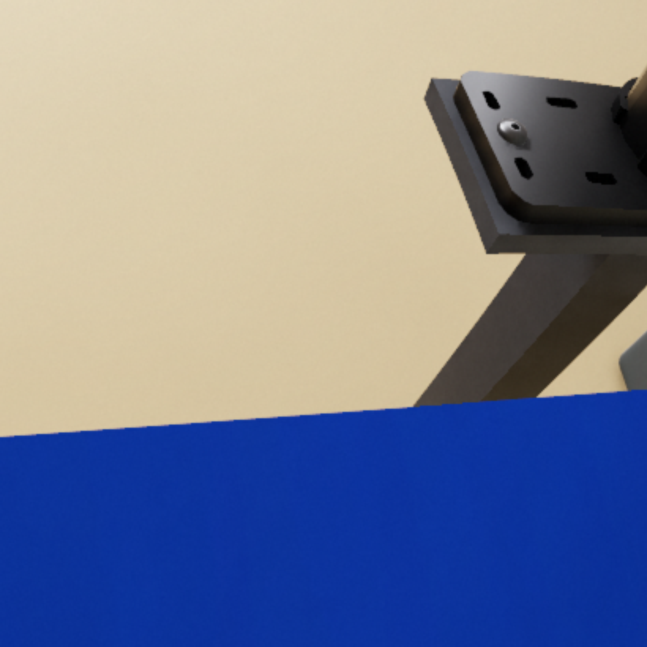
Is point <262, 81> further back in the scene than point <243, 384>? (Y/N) Y
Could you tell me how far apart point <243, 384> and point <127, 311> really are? About 8.0 inches, straight-line.
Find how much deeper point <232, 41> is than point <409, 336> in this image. The gap is 10.8 inches.
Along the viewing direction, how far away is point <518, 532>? It's roughly 8.3 inches from the lens.
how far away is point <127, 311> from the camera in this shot 42.5 inches.
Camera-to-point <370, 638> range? Estimated at 7.3 inches.
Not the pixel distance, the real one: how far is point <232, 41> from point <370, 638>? 55.9 inches
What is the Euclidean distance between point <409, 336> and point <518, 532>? About 37.7 inches, straight-line.
